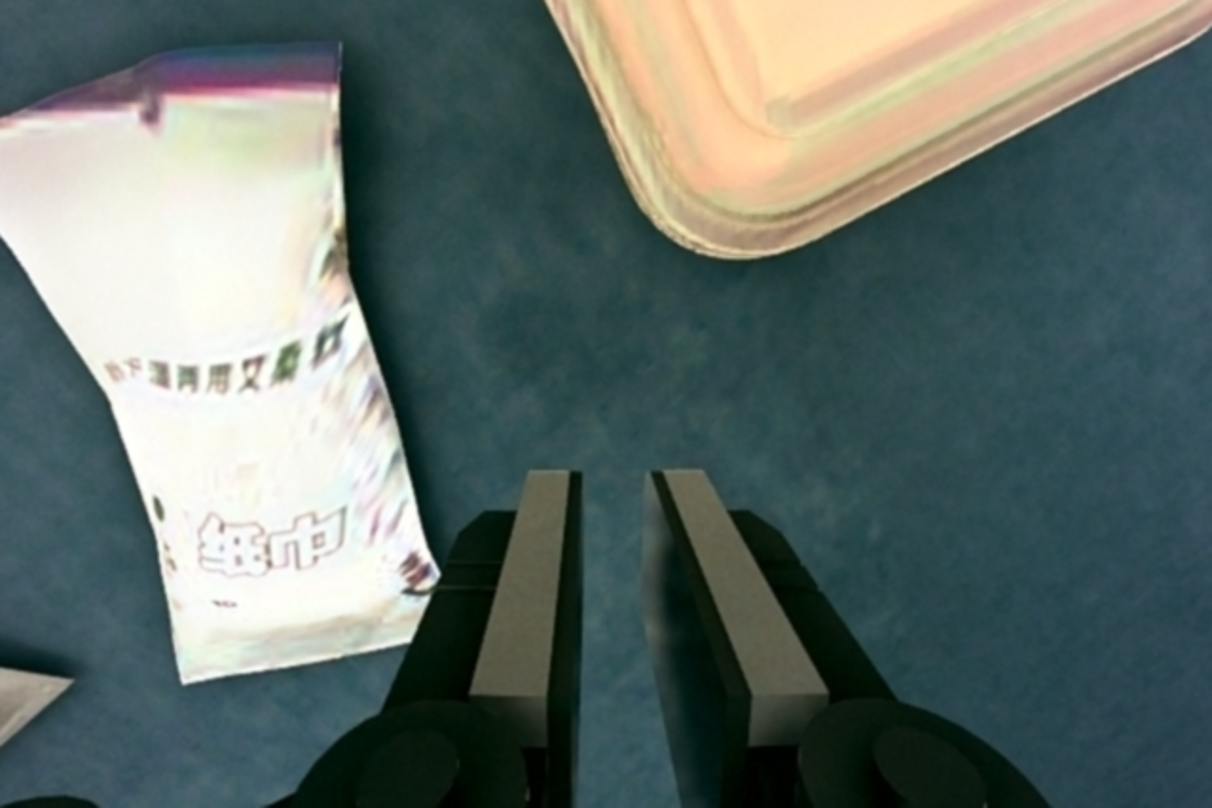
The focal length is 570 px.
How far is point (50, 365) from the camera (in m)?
0.206
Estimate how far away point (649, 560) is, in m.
0.070
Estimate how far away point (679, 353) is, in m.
0.229
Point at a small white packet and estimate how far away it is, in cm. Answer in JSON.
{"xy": [238, 294], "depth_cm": 17.6}
